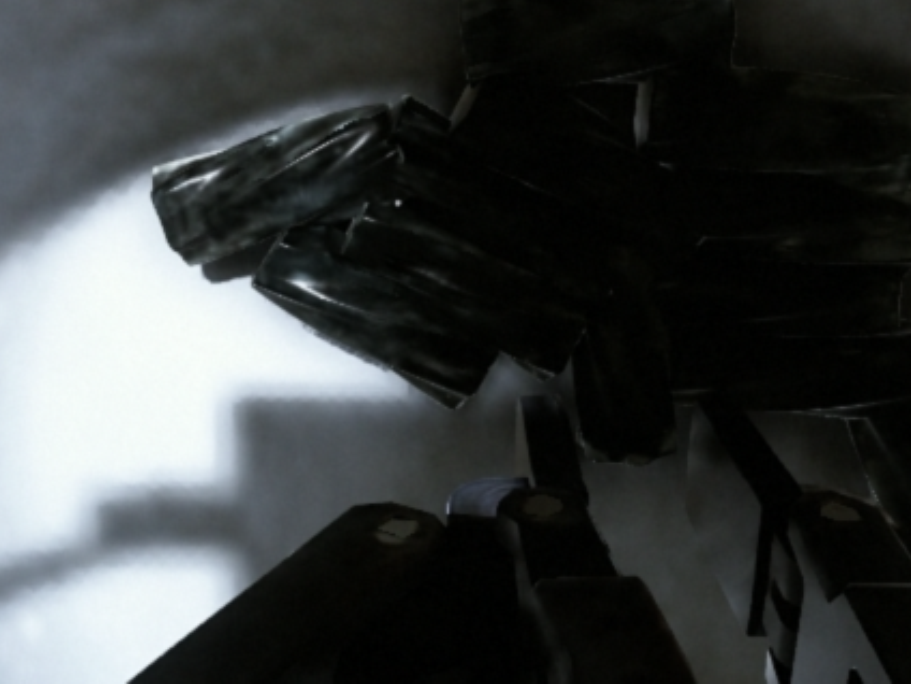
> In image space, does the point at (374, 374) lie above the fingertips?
yes
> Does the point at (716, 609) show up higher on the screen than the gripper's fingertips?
no
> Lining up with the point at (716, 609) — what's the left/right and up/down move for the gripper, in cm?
right 2.3 centimetres, then down 4.1 centimetres
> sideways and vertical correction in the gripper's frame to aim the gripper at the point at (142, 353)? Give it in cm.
left 8.5 centimetres, then up 1.4 centimetres
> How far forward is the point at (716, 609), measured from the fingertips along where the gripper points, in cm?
roughly 1.3 centimetres
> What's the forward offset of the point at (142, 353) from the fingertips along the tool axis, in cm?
roughly 1.3 centimetres
